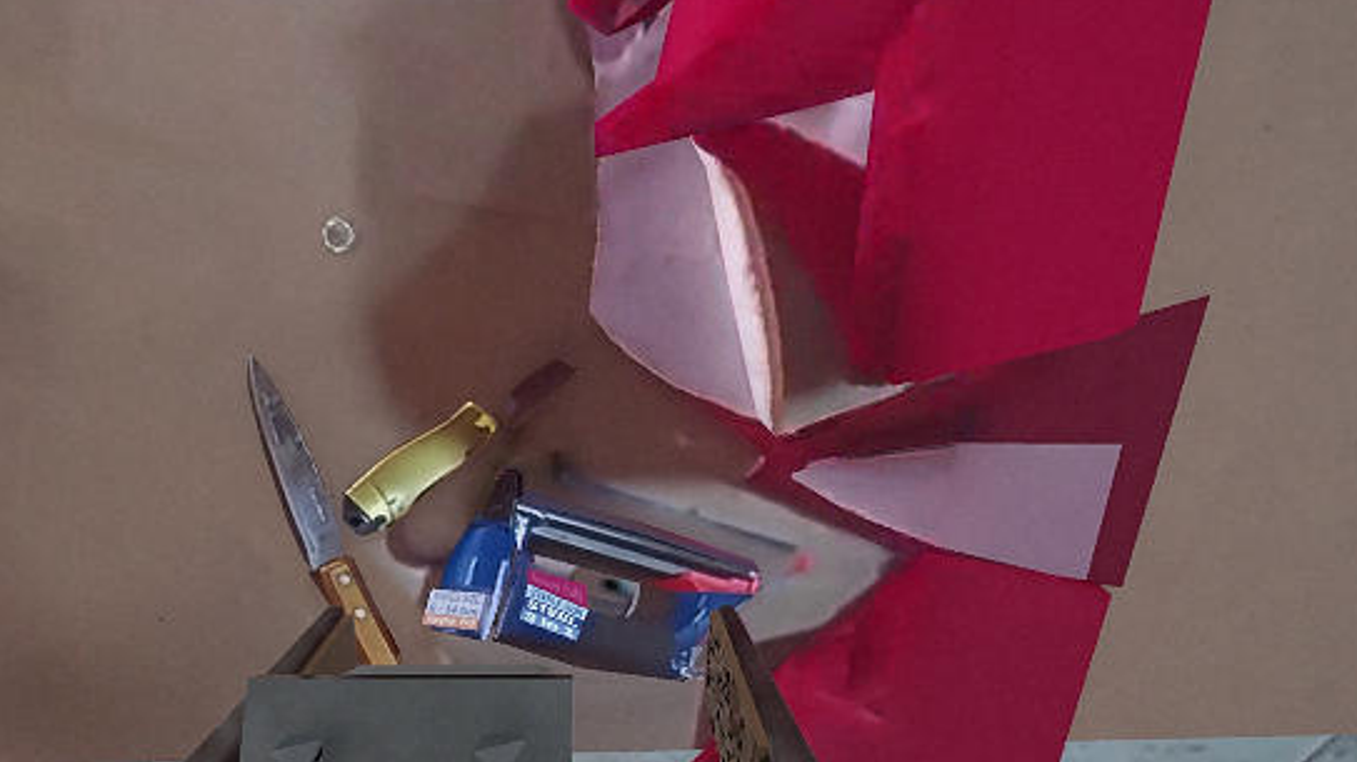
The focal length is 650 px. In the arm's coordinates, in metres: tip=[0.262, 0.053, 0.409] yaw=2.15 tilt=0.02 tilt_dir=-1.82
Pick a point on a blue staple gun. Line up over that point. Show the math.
Blue staple gun: at (643, 640)
Spot straight below the gripper: (580, 408)
Error right in the image ≈ 0.049 m
Error up in the image ≈ -0.177 m
Image right, in the arm's axes = (cos(yaw), sin(yaw)) = (cos(2.15), sin(2.15)) = (-0.547, 0.837)
Image up, in the arm's axes = (-sin(yaw), cos(yaw)) = (-0.837, -0.547)
Move = error right × image right + error up × image up = 0.049 × (-0.547, 0.837) + (-0.177) × (-0.837, -0.547) = (0.121, 0.138) m
Target = tip + move = (0.262, 0.053) + (0.121, 0.138) = (0.383, 0.191) m
Distance to move = √(0.121² + 0.138²) = 0.184 m
Lined up to begin with (within 0.02 m)? 0.184 ≥ 0.02, so no
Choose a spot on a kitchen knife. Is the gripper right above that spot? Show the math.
Kitchen knife: at (278, 425)
Spot straight below the gripper: (580, 408)
Error right in the image ≈ -0.228 m
Error up in the image ≈ -0.014 m
Image right, in the arm's axes = (cos(yaw), sin(yaw)) = (cos(2.15), sin(2.15)) = (-0.547, 0.837)
Image up, in the arm's axes = (-sin(yaw), cos(yaw)) = (-0.837, -0.547)
Move = error right × image right + error up × image up = -0.228 × (-0.547, 0.837) + (-0.014) × (-0.837, -0.547) = (0.136, -0.183) m
Target = tip + move = (0.262, 0.053) + (0.136, -0.183) = (0.398, -0.130) m
Distance to move = √(0.136² + (-0.183)²) = 0.228 m
Lined up (within 0.02 m)? 0.228 ≥ 0.02, so no
